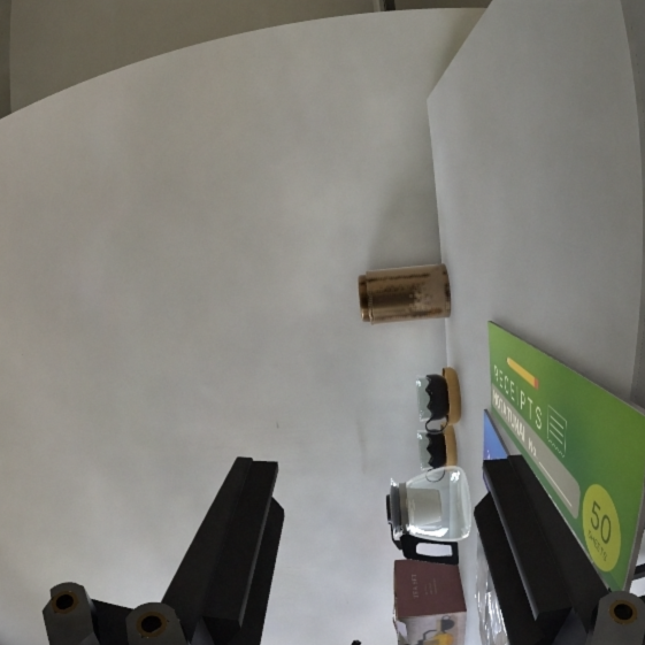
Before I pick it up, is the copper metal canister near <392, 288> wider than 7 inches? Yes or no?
No.
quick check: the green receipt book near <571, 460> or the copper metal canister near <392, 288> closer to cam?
The green receipt book.
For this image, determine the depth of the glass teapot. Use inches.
23.8 inches.
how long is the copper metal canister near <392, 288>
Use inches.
5.0 inches.
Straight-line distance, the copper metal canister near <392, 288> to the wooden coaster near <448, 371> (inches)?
6.1 inches.
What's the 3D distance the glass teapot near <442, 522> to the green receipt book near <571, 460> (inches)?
17.2 inches.
